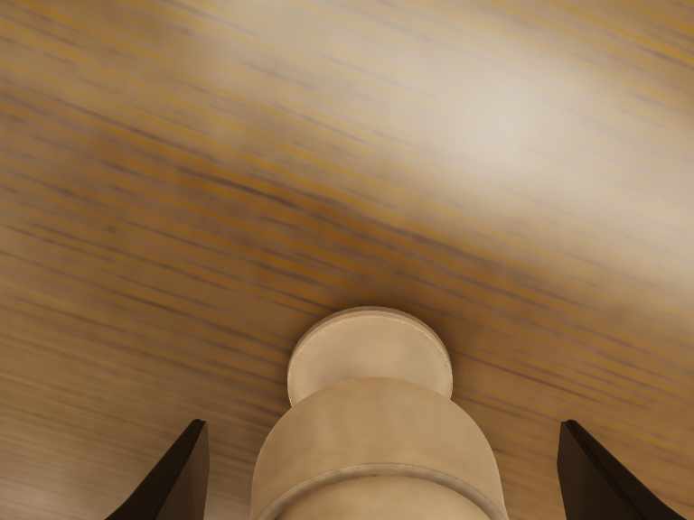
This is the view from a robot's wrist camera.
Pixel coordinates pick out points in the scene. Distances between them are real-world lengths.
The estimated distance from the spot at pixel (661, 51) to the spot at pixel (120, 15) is 11.0 cm.
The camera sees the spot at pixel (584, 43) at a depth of 12.0 cm.
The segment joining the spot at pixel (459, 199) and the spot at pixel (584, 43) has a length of 4.0 cm.
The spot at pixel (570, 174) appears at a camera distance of 13.1 cm.
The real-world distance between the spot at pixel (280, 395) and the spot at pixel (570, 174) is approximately 8.9 cm.
